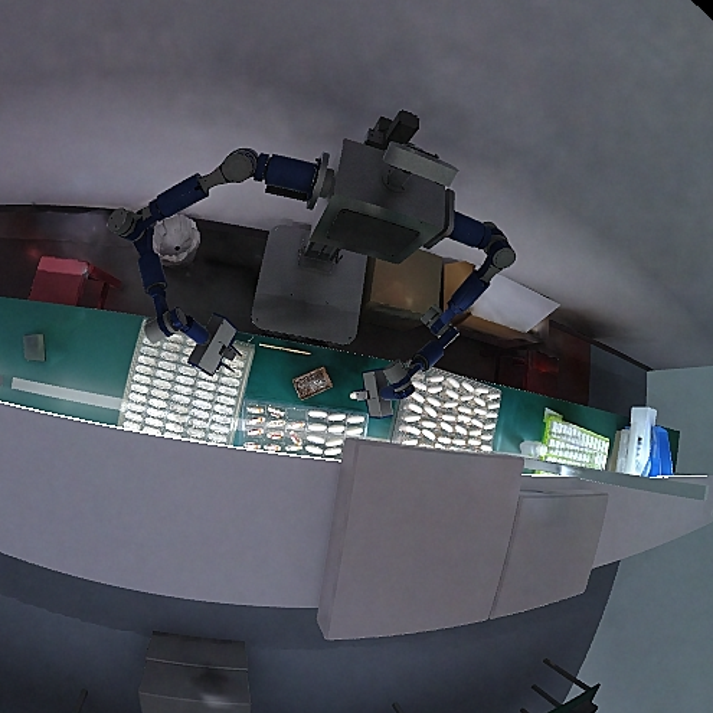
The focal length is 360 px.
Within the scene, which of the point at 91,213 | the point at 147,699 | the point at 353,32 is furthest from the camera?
the point at 91,213

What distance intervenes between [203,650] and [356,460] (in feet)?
6.303

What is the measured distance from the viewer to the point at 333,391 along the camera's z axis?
1.312 m

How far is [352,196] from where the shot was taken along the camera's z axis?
76.9 cm

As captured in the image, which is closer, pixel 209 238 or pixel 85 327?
pixel 85 327

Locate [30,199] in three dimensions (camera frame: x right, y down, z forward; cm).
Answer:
(-191.8, -101.8, 141.8)

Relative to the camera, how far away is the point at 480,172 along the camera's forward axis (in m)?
1.221

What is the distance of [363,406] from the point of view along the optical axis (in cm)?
134.2

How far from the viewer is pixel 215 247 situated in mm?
1948

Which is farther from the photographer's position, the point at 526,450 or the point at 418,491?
the point at 526,450

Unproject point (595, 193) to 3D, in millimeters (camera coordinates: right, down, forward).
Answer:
(941, -662, 1127)

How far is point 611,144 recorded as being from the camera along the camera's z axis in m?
0.861

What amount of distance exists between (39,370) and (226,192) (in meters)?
1.152

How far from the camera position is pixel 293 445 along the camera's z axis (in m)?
1.232

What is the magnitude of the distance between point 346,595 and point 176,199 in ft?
3.076

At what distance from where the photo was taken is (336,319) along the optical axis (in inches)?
69.03

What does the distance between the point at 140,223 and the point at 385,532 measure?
0.895 metres
